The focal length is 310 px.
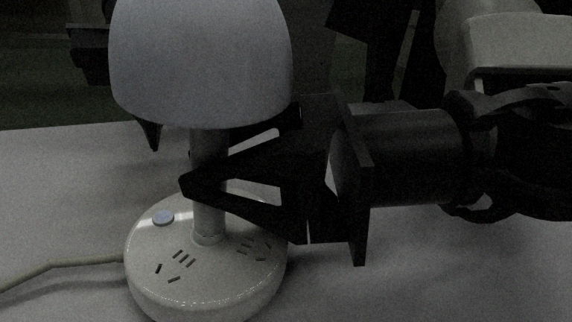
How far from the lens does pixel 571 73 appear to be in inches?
7.65

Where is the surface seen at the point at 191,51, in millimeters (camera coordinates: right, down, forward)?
(-35, -40, 112)

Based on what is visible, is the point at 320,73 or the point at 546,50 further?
the point at 320,73

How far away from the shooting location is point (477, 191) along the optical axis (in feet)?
0.533

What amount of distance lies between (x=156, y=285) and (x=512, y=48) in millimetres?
282

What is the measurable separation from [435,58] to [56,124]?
6.013 ft

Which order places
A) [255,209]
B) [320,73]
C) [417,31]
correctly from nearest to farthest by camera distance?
[255,209] < [320,73] < [417,31]

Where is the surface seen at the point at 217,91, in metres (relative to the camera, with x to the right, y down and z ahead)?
(-0.026, -0.027, 0.120)

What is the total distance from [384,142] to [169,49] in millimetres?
111

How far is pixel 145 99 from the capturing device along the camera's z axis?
12.2 cm

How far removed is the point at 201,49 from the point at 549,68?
21.7cm

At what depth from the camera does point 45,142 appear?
13.65 inches

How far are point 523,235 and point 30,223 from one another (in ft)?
1.451

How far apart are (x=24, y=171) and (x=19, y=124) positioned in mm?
1548

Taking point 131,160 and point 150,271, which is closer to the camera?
point 150,271

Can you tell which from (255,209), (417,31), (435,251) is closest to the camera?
(255,209)

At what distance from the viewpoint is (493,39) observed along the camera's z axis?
0.226 meters

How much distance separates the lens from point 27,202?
0.270 meters

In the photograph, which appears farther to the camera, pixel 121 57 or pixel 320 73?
pixel 320 73

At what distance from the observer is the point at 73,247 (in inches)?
9.33

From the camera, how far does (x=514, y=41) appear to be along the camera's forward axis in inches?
8.66

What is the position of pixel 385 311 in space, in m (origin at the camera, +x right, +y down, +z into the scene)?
(0.071, 0.107, 0.219)

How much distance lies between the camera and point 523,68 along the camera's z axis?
201 mm
